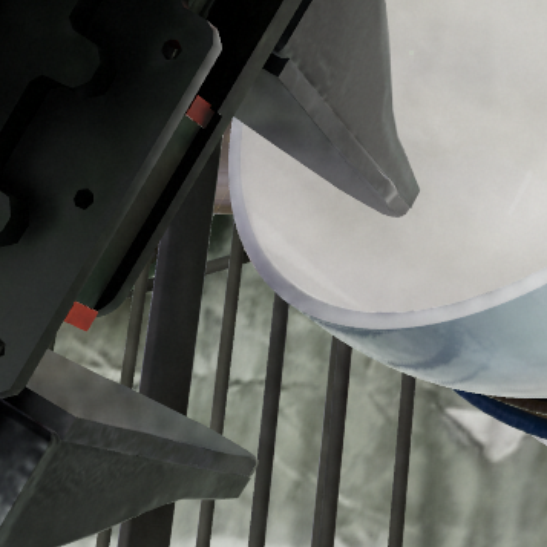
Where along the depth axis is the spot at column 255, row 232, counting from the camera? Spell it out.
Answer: forty centimetres
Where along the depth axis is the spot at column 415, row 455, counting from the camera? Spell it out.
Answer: fifty-four centimetres
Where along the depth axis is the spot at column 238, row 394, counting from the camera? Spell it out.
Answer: fifty-eight centimetres
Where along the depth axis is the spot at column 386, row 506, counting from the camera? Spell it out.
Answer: fifty-three centimetres
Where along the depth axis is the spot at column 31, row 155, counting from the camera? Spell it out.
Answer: thirty-one centimetres
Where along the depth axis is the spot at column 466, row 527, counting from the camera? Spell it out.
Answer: fifty-two centimetres
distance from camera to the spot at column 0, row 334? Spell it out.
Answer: thirty-one centimetres
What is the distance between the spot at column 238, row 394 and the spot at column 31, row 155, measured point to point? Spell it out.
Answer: twenty-seven centimetres
